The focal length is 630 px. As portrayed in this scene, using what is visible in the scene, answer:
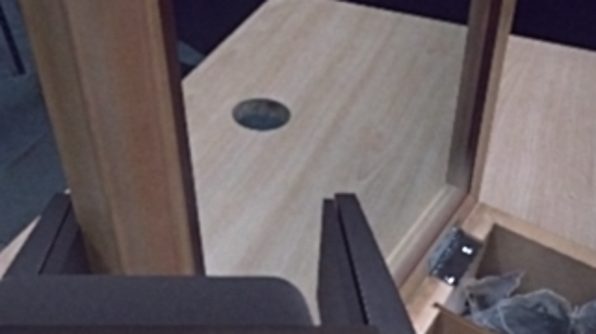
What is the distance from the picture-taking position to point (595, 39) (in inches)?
57.08

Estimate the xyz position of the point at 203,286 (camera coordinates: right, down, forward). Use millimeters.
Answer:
(-7, 8, 42)

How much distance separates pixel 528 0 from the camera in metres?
1.515

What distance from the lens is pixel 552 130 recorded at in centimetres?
53.8

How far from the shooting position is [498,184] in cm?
47.8

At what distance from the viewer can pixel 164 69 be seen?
10.3 centimetres

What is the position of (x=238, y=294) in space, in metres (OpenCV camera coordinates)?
(-0.004, 0.008, 0.041)

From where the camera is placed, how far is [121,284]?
0.139 ft

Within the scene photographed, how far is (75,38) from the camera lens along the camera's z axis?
8.5 centimetres

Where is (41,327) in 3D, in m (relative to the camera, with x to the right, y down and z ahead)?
(-0.012, 0.008, 0.029)

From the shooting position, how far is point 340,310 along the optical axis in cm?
10.1

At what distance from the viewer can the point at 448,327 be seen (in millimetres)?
290
